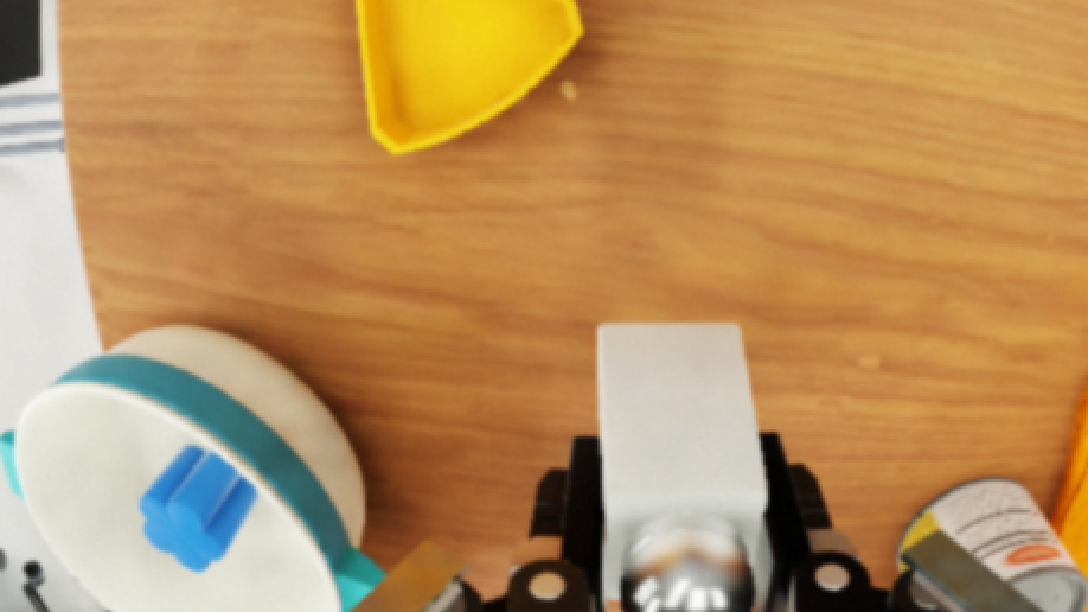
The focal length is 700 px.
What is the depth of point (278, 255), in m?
0.21
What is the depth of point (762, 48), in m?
0.19
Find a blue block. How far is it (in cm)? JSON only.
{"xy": [207, 489], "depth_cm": 21.4}
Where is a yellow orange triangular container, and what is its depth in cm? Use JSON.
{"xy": [434, 53], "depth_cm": 18.6}
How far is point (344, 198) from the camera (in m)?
0.20
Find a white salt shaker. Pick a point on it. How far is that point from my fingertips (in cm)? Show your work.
Where the fingertips would meet: pixel (675, 474), depth: about 14.5 cm
White salt shaker: pixel (686, 537), depth: about 11.0 cm
Ahead = object depth - fingertip depth = 11.0 - 14.5 = -3.5 cm
Right of the fingertips: about 0.0 cm
Down from the fingertips: about 0.0 cm
Distance = sqrt(ahead^2 + right^2 + down^2) = sqrt((-3.5)^2 + 0.0^2 + 0.0^2) = 3.5 cm
